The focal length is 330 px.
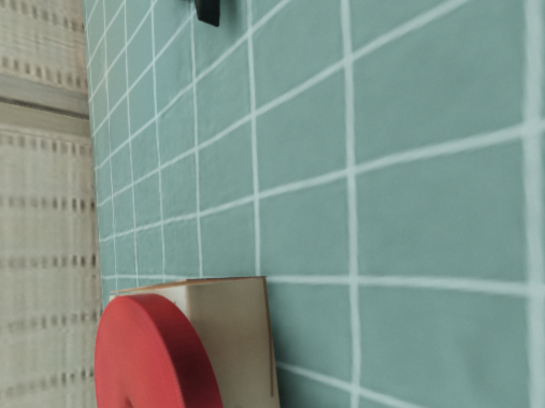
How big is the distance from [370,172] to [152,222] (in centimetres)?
16.2

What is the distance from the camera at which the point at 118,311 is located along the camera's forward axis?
12.6 cm

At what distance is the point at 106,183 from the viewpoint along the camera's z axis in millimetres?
303

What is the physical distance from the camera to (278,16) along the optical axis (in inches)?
6.53

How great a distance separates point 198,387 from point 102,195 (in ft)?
0.895

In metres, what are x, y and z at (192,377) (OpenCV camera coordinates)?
(-0.026, 0.057, 0.095)

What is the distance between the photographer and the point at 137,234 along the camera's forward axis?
251 mm

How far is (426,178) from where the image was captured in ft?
0.385

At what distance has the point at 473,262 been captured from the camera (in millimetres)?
106

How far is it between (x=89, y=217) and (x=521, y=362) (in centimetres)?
37.0

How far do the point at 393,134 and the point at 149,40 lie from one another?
203mm

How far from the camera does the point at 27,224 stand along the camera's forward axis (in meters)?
0.293

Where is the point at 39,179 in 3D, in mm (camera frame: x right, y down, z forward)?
(-253, -28, 315)

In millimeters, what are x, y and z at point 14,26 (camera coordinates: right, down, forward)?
(-281, -189, 339)

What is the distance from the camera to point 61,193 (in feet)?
1.078

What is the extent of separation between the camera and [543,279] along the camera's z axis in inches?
3.81

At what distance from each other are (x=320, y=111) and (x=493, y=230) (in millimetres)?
71
